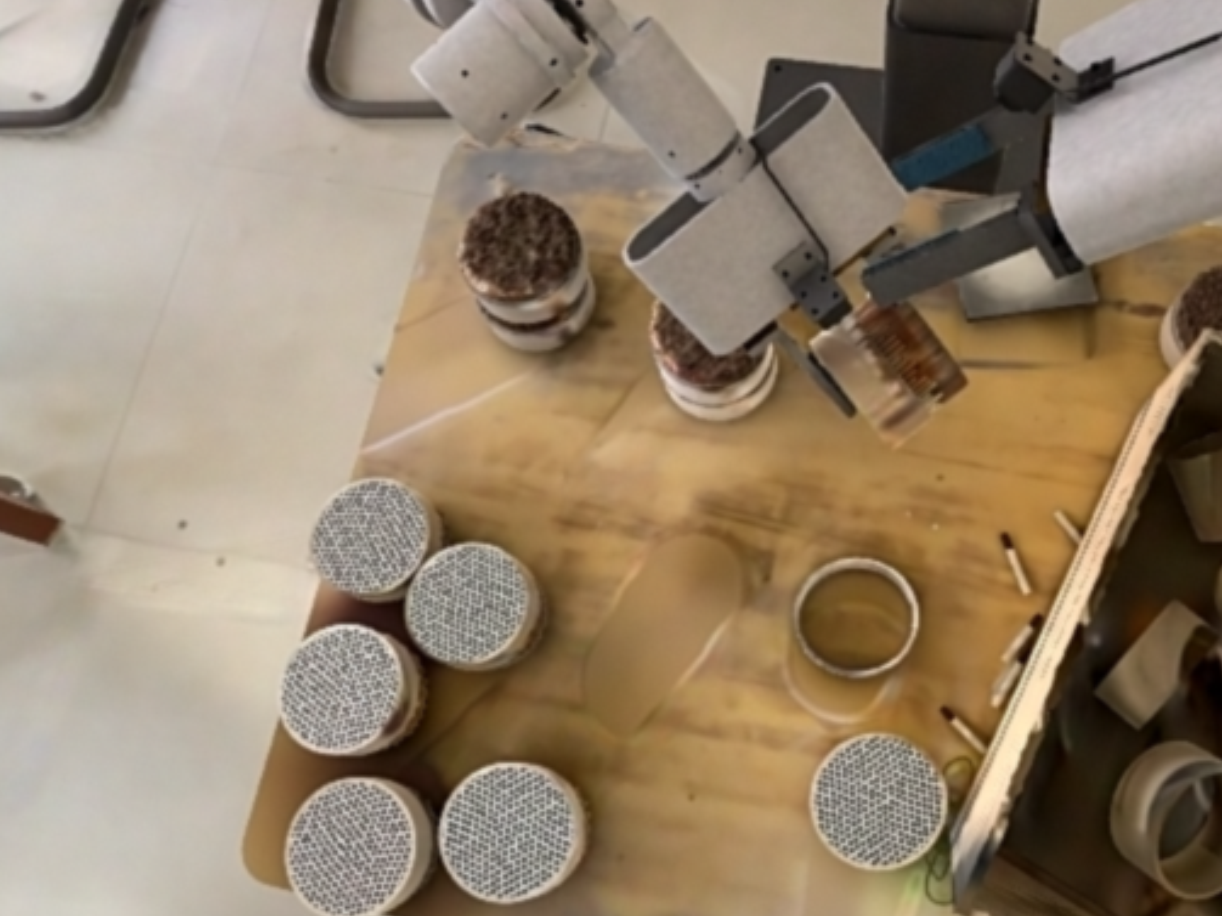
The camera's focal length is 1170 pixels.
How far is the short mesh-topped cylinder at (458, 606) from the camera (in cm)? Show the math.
Real span ≈ 10.7 cm
Opposite edges: (406, 606), (546, 606)
Apparent span = 546 - 406 = 140 px
Depth = focal length * real span / apparent span = 1170 * 10.7 / 140 = 89.4 cm
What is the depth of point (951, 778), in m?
0.904
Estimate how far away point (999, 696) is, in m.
0.912
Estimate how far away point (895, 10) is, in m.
1.121
